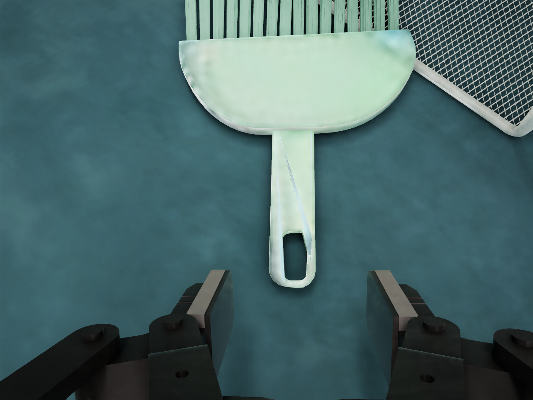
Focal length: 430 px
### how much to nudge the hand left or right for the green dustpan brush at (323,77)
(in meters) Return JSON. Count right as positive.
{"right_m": 0.012}

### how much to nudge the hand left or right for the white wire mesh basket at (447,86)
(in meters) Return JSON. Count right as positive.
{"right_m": 0.075}

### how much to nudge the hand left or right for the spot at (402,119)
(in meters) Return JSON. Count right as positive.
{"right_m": 0.053}

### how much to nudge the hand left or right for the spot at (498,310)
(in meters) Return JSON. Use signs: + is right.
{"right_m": 0.095}

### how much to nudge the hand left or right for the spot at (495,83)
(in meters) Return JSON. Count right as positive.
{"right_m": 0.101}

